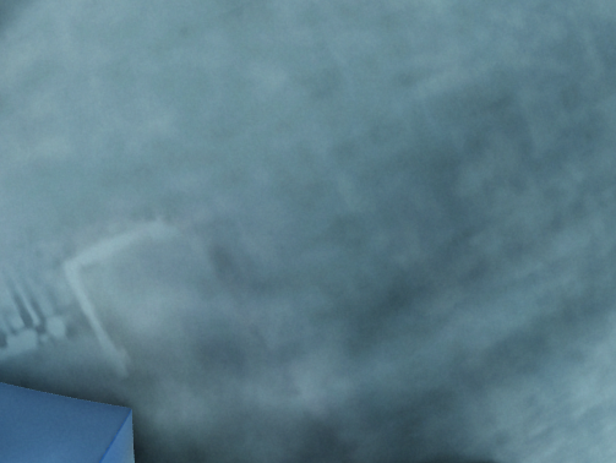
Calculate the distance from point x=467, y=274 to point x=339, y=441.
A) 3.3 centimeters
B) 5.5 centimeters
B
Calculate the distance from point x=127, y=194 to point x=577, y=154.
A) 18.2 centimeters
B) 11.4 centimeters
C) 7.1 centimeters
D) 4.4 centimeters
B
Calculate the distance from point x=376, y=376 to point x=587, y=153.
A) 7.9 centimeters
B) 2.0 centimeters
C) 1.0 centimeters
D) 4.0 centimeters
A
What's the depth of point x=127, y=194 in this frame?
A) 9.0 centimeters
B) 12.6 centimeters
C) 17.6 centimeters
B
